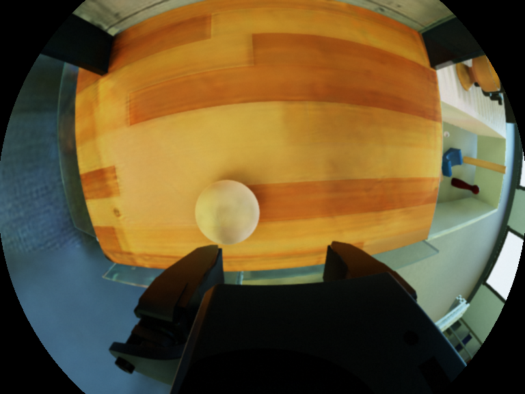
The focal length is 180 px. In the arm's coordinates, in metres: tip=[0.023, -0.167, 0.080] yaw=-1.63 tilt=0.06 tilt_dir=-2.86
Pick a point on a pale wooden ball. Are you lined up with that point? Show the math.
Pale wooden ball: at (219, 219)
Going straight down, the gripper lands at: (269, 217)
Error right in the image ≈ -0.029 m
Error up in the image ≈ 0.017 m
Image right, in the arm's axes = (cos(yaw), sin(yaw)) = (cos(-1.63), sin(-1.63)) = (-0.059, -0.998)
Image up, in the arm's axes = (-sin(yaw), cos(yaw)) = (0.998, -0.059)
Move = error right × image right + error up × image up = -0.029 × (-0.059, -0.998) + 0.017 × (0.998, -0.059) = (0.019, 0.028) m
Target = tip + move = (0.023, -0.167) + (0.019, 0.028) = (0.042, -0.139) m
Distance to move = √(0.019² + 0.028²) = 0.034 m
Lined up (within 0.02 m)? 0.034 ≥ 0.02, so no
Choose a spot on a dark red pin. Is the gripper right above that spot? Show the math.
Dark red pin: at (455, 182)
Going straight down, the gripper lands at: (269, 217)
Error right in the image ≈ 0.384 m
Error up in the image ≈ 0.020 m
Image right, in the arm's axes = (cos(yaw), sin(yaw)) = (cos(-1.63), sin(-1.63)) = (-0.059, -0.998)
Image up, in the arm's axes = (-sin(yaw), cos(yaw)) = (0.998, -0.059)
Move = error right × image right + error up × image up = 0.384 × (-0.059, -0.998) + 0.020 × (0.998, -0.059) = (-0.003, -0.384) m
Target = tip + move = (0.023, -0.167) + (-0.003, -0.384) = (0.020, -0.551) m
Distance to move = √((-0.003)² + (-0.384)²) = 0.384 m
Lined up (within 0.02 m)? 0.384 ≥ 0.02, so no
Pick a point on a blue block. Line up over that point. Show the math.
Blue block: at (456, 156)
Going straight down, the gripper lands at: (269, 217)
Error right in the image ≈ 0.358 m
Error up in the image ≈ 0.072 m
Image right, in the arm's axes = (cos(yaw), sin(yaw)) = (cos(-1.63), sin(-1.63)) = (-0.059, -0.998)
Image up, in the arm's axes = (-sin(yaw), cos(yaw)) = (0.998, -0.059)
Move = error right × image right + error up × image up = 0.358 × (-0.059, -0.998) + 0.072 × (0.998, -0.059) = (0.051, -0.362) m
Target = tip + move = (0.023, -0.167) + (0.051, -0.362) = (0.074, -0.529) m
Distance to move = √(0.051² + (-0.362)²) = 0.366 m
Lined up before moving (within 0.02 m)? 0.366 ≥ 0.02, so no
